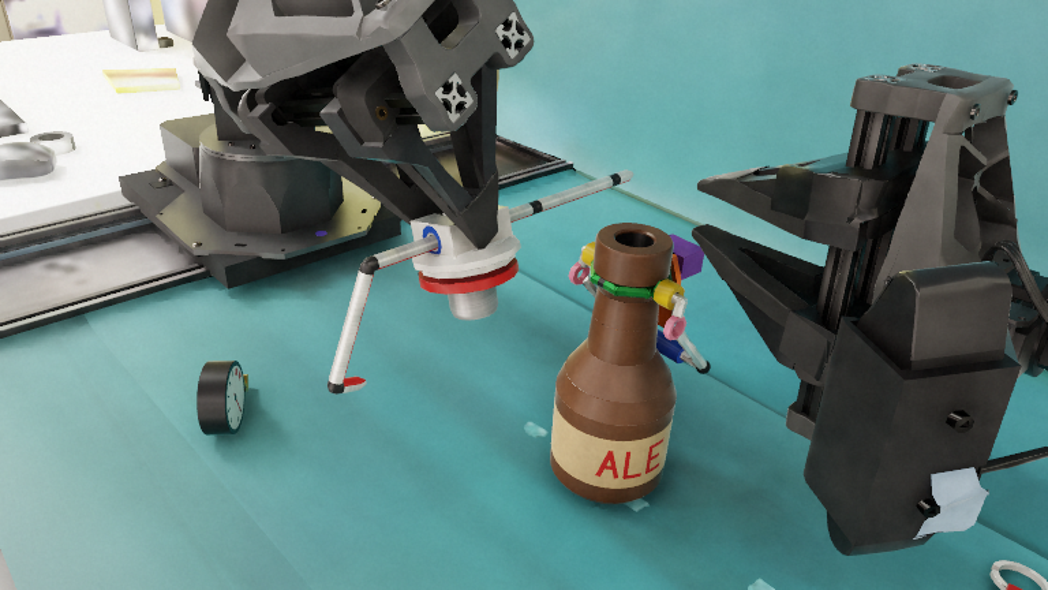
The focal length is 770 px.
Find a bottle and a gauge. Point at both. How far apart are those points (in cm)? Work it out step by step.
Bottle: at (628, 418), depth ≈ 45.1 cm
Gauge: at (221, 387), depth ≈ 50.1 cm
Offset across the image ≈ 25.9 cm
Depth offset = 50.1 - 45.1 = 5.0 cm
Total distance = √(offset across the image² + depth offset²) = √(25.9² + 5.0²) = 26.4 cm
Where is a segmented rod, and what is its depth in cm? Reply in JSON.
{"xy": [358, 297], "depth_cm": 30.0}
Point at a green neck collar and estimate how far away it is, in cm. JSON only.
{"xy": [663, 287], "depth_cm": 42.1}
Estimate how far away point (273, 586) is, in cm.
42.3
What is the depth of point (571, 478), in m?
0.486
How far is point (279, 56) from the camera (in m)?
0.233
